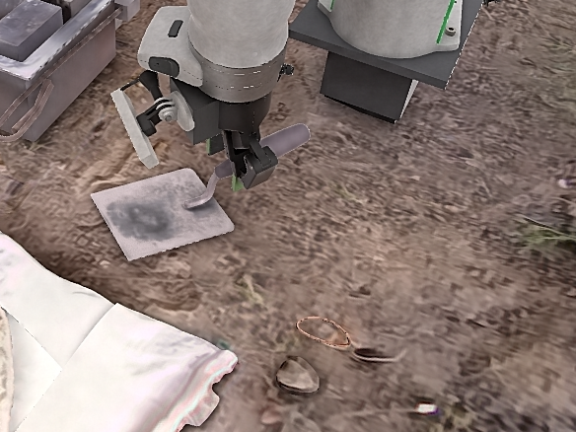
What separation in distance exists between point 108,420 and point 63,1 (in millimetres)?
522

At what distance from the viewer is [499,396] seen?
72.0 cm

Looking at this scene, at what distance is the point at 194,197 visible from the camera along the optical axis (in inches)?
33.18

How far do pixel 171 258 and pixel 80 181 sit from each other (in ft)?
0.50

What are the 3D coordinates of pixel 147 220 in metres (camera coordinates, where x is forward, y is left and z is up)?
(0.801, 0.158, -0.005)

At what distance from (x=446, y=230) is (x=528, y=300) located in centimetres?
12.3

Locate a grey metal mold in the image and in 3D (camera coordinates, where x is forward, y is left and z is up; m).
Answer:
(8, 79), at (0.792, 0.320, 0.156)

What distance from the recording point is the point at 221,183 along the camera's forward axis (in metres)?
0.89

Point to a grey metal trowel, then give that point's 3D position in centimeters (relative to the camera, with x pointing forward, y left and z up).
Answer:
[154, 202], at (82.3, 15.4, 1.5)

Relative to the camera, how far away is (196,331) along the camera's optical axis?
725 millimetres

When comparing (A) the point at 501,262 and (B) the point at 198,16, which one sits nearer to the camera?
(B) the point at 198,16

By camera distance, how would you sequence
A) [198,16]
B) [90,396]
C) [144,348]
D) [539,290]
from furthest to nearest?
[539,290]
[144,348]
[90,396]
[198,16]

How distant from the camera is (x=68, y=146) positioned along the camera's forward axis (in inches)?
34.09

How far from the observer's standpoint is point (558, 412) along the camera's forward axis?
0.72 metres

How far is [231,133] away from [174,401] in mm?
264

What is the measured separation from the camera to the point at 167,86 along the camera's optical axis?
38.76 inches

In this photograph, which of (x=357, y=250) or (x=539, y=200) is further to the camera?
(x=539, y=200)

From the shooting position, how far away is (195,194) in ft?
2.78

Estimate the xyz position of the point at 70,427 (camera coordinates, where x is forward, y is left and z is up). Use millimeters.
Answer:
(600, 182, -177)
